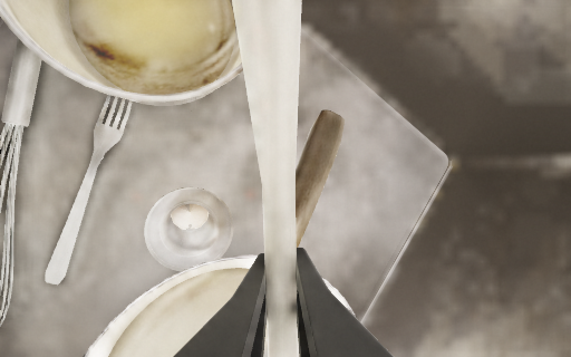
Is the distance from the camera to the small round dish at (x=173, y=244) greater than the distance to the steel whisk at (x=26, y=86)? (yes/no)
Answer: yes
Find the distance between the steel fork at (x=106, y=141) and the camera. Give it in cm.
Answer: about 30.5 centimetres
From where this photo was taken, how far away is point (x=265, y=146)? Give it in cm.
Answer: about 7.7 centimetres
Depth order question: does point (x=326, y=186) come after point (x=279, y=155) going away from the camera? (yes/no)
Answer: yes
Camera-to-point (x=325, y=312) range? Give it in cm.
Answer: about 7.8 centimetres
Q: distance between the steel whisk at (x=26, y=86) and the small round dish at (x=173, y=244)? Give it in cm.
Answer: about 20.2 centimetres
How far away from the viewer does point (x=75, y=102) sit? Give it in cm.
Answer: about 30.2 centimetres
